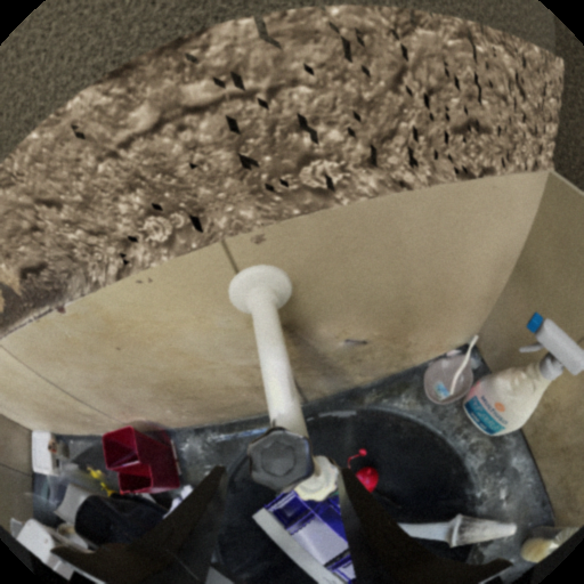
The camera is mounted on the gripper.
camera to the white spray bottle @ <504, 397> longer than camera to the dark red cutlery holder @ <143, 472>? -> No.
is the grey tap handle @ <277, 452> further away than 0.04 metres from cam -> Yes.
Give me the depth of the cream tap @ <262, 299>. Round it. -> 0.19 metres.
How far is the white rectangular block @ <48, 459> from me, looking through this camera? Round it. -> 0.38 metres.
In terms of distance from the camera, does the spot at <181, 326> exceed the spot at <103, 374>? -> No.
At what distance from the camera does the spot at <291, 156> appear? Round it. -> 0.15 metres.
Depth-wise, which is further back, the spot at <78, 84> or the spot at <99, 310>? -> The spot at <99, 310>.
